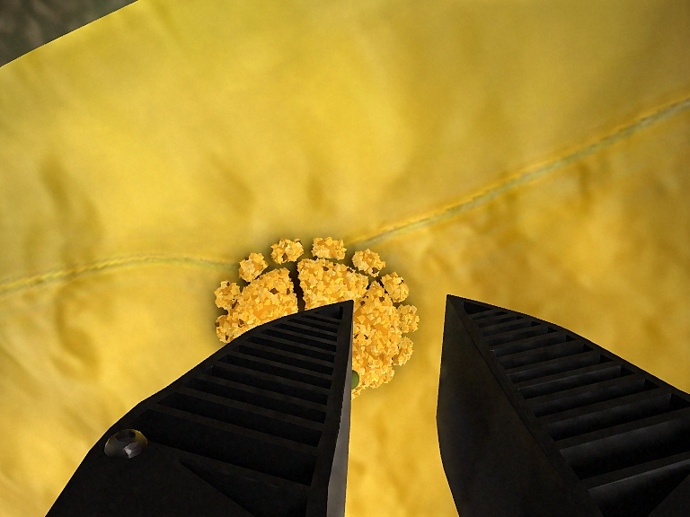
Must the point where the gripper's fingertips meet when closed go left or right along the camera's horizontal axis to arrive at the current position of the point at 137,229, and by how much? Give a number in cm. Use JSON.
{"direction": "left", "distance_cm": 6.7}

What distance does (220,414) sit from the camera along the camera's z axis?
0.218 feet

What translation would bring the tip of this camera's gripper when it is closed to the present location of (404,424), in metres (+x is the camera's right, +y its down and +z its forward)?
(0.012, 0.038, 0.109)

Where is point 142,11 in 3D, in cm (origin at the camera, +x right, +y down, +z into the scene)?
(-4.7, -5.8, 14.1)

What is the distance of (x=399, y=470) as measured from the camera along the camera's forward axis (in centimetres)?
21.4

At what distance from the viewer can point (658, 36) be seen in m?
0.148

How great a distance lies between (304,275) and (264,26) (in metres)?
0.069

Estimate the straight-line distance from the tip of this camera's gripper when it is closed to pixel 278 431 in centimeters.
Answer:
4.0

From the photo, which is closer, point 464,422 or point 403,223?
point 464,422

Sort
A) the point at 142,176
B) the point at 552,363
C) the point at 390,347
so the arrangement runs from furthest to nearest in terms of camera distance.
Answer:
the point at 390,347
the point at 142,176
the point at 552,363

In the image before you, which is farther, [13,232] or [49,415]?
[49,415]

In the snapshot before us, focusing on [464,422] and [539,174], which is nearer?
[464,422]

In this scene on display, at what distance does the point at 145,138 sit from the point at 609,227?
0.424 ft

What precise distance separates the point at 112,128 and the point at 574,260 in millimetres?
132

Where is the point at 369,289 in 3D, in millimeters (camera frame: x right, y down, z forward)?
(8, 10, 189)

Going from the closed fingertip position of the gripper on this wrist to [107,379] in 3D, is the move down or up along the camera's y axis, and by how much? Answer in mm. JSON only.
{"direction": "down", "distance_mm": 20}

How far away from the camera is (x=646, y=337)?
0.177m

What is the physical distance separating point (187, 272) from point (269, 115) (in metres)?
0.061

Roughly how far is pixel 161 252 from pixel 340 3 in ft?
0.290

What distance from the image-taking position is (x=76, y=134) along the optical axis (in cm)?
15.5

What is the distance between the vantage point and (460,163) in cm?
17.3

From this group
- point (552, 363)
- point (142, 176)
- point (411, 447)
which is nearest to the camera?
point (552, 363)

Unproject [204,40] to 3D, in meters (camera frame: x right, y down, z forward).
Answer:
(-0.035, -0.054, 0.149)

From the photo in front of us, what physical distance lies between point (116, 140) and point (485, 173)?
10.1cm

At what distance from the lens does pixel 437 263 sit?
191 millimetres

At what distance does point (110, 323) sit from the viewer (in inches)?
7.27

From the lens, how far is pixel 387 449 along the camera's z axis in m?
0.212
